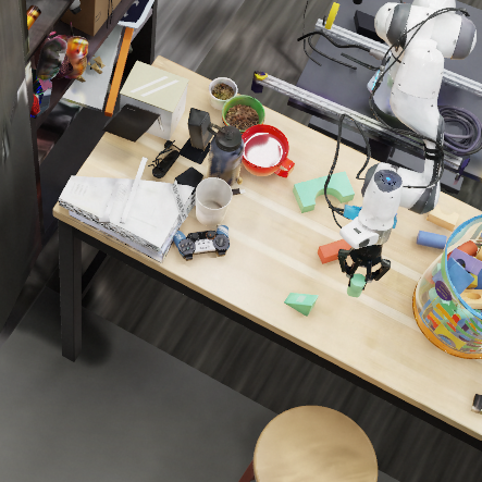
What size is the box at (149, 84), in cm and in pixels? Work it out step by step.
Real size ≈ 15.8 cm
Opposite edges: (128, 77), (181, 96)
Apparent size = √((181 - 128)² + (96 - 77)²) = 56 px
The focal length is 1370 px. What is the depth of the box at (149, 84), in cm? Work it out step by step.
Distance from the camera = focal length · real size / apparent size = 1370 · 15.8 / 56 = 386.5 cm
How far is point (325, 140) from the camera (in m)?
3.885
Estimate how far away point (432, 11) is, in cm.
331.4
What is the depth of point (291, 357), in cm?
466.6
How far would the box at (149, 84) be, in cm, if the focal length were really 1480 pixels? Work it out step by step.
Distance from the camera = focal length · real size / apparent size = 1480 · 15.8 / 56 = 417.6 cm
